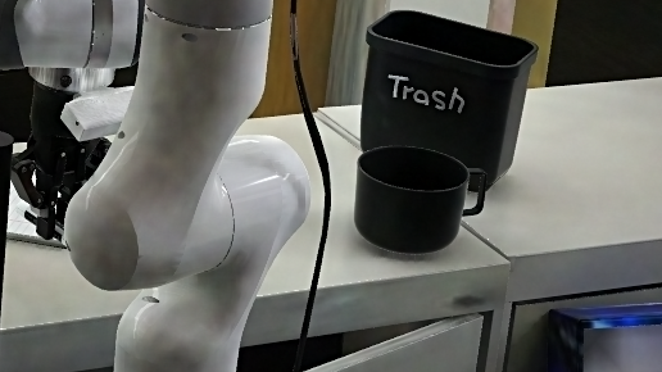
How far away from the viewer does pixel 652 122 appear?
3756 mm

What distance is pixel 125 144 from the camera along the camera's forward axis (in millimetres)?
2550

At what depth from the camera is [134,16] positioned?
288.9 cm

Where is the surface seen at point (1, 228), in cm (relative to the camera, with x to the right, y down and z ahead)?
(-23.8, 3.1, 214.2)

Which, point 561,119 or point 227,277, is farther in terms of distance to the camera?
point 561,119

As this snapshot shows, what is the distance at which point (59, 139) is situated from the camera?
305.2 cm

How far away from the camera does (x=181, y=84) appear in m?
2.520

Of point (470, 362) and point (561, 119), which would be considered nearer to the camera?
point (470, 362)

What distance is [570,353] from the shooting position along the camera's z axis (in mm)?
3323

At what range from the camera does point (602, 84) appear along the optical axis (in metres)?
3.869

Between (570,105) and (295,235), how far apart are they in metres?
0.614

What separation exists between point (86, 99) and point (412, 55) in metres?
0.561

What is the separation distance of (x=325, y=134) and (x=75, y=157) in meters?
0.583

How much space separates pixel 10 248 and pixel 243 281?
2.006 ft

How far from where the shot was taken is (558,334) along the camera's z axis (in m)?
3.349

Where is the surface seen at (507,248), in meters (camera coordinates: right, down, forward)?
(0.199, 0.070, 3.331)

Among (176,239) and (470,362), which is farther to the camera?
(470,362)
